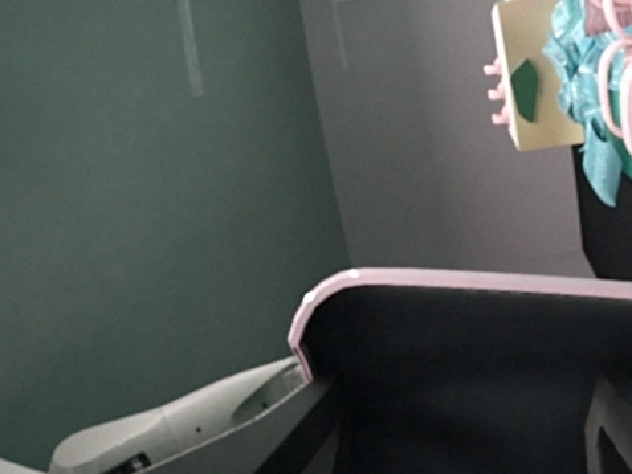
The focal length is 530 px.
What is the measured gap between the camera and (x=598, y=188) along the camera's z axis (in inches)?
33.50

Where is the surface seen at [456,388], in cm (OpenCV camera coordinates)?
(2.8, 3.3, 10.6)

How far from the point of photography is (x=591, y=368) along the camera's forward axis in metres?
0.090

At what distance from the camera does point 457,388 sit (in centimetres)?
10.6

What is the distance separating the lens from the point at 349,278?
84 millimetres

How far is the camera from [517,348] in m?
0.094

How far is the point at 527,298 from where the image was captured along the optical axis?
0.262ft

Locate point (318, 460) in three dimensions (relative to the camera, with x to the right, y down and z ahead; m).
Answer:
(-0.001, 0.046, 0.102)

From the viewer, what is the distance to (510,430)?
10.7 cm

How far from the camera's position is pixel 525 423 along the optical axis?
0.343 feet

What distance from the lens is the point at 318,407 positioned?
3.55 inches
